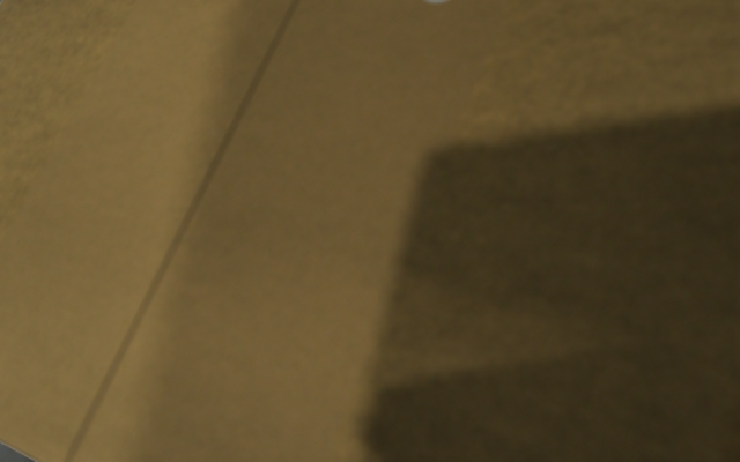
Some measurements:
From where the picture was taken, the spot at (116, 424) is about 69 mm away.
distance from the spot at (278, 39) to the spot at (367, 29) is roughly 10 mm
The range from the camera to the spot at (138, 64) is 91 mm.
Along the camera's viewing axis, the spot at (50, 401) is 73 mm out.
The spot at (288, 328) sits 66 mm from the camera.
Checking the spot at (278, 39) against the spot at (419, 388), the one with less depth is the spot at (419, 388).
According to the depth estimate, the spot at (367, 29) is 77 mm from the camera.
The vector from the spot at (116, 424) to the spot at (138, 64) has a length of 42 mm.
